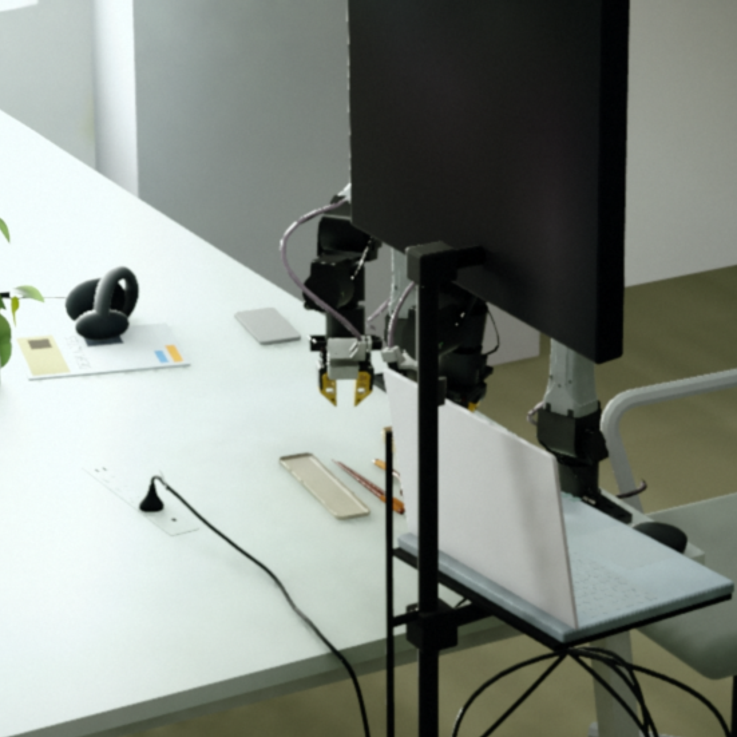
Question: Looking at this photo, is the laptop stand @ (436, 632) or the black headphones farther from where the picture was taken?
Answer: The black headphones

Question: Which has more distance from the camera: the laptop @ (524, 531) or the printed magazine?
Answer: The printed magazine

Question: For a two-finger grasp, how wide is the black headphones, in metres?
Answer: 0.12m

